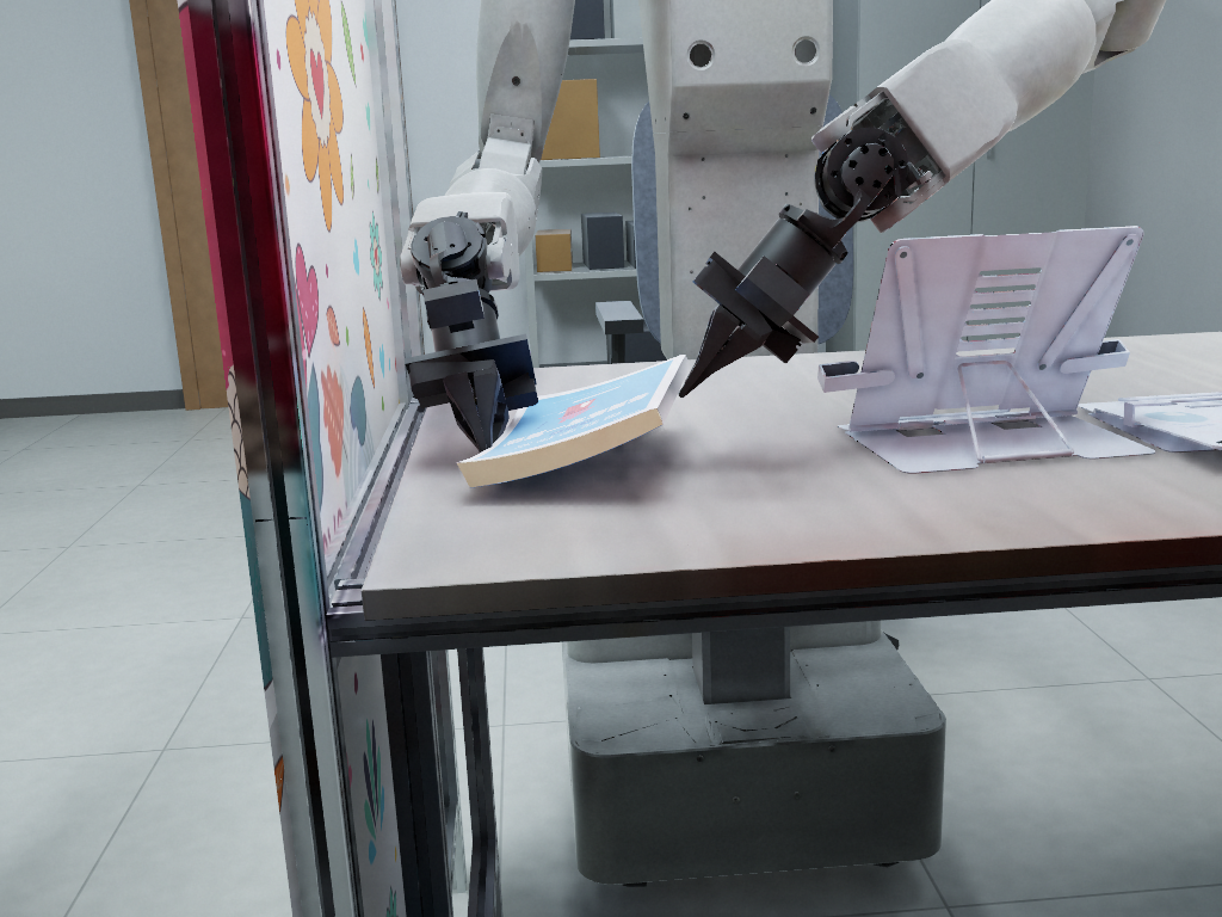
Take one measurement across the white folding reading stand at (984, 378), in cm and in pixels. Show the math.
True size ≈ 17.5 cm
Edges: (977, 235), (989, 463)
Size in the image = √((989 − 977)² + (463 − 235)²) = 228 px
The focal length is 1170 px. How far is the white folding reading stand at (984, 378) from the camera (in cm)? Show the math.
Distance = focal length × true size / size in the image = 1170 × 17.5 / 228 = 89.8 cm
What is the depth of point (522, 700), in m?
2.20
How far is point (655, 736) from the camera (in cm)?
153.0
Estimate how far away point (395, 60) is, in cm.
134.7
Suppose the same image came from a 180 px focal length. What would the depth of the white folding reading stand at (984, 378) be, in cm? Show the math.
Distance = focal length × true size / size in the image = 180 × 17.5 / 228 = 13.8 cm
